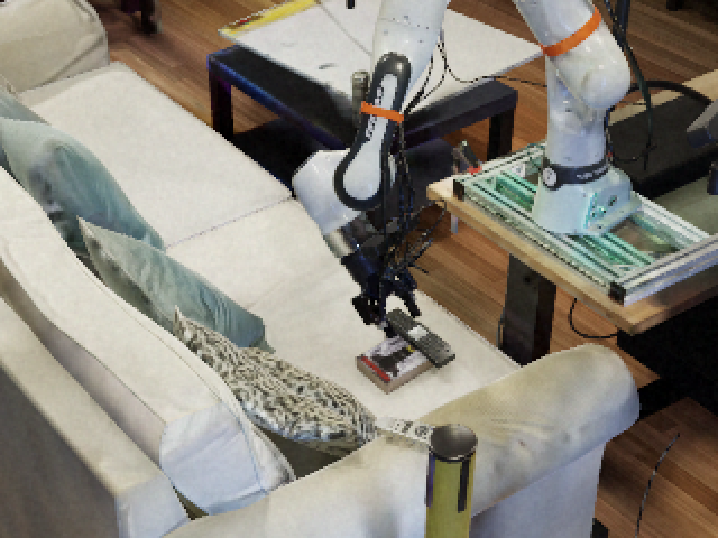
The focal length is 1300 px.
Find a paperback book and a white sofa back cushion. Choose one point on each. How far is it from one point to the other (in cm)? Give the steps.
Paperback book: at (380, 368), depth ≈ 269.2 cm
White sofa back cushion: at (111, 330), depth ≈ 226.3 cm
Offset in the image plane ≈ 51.6 cm
Depth offset = 269.2 - 226.3 = 42.9 cm
Total distance = sqrt(offset in the image plane^2 + depth offset^2) = sqrt(51.6^2 + 42.9^2) = 67.1 cm
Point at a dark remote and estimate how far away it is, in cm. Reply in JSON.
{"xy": [422, 337], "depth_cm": 270.8}
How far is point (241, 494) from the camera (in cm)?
217.4
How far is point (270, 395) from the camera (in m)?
2.343
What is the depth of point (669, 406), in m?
3.322
